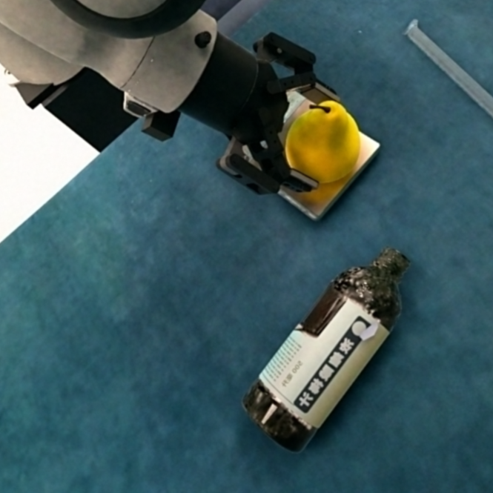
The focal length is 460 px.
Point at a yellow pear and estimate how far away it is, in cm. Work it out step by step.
Pixel: (328, 150)
Endpoints: (292, 124), (357, 158)
Size in the image = √((357 − 292)² + (158 − 124)²) = 73 px
Actual size ≈ 7.1 cm
Distance = focal length × actual size ÷ size in the image = 460 × 7.1 ÷ 73 = 44.7 cm
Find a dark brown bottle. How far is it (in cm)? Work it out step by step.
Pixel: (329, 324)
Endpoints: (265, 433), (400, 252)
Size in the image = √((400 − 265)² + (433 − 252)²) = 226 px
Actual size ≈ 19.4 cm
Distance = focal length × actual size ÷ size in the image = 460 × 19.4 ÷ 226 = 39.5 cm
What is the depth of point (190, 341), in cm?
49.3
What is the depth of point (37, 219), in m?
0.60
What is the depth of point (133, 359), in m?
0.51
